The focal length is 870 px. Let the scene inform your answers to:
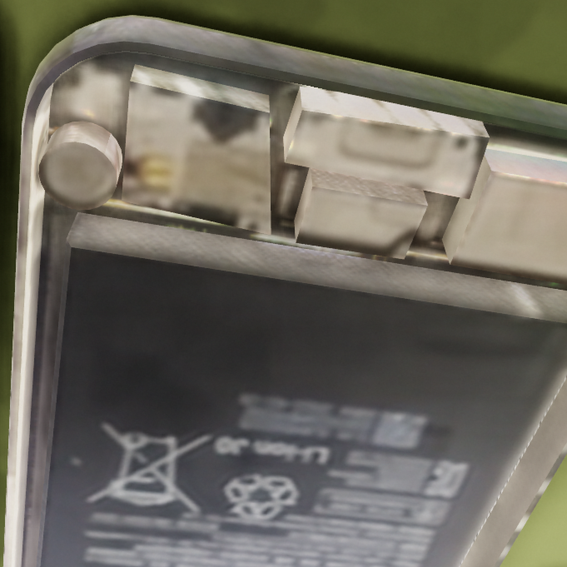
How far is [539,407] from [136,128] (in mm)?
59

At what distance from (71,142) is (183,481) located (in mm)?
48

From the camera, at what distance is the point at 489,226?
9.5cm

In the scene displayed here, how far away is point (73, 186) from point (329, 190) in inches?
1.06

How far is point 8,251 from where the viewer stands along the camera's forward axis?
10.5 cm

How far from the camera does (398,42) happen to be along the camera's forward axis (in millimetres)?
91

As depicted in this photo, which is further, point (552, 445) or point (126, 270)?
point (552, 445)

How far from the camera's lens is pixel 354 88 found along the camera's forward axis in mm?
83

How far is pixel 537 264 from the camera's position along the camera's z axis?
9.8 centimetres

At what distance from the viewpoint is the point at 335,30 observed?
0.09m

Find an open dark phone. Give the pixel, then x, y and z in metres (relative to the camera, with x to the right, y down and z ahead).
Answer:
(256, 441), at (-0.003, 0.020, 0.110)

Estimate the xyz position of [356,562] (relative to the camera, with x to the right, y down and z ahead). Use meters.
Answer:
(0.011, 0.041, 0.125)

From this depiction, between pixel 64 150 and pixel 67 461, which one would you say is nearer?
pixel 64 150

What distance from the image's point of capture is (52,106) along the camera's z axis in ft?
0.30

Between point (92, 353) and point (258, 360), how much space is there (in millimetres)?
19

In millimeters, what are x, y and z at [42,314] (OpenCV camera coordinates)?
(-30, 4, 107)

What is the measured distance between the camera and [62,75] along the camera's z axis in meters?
0.09
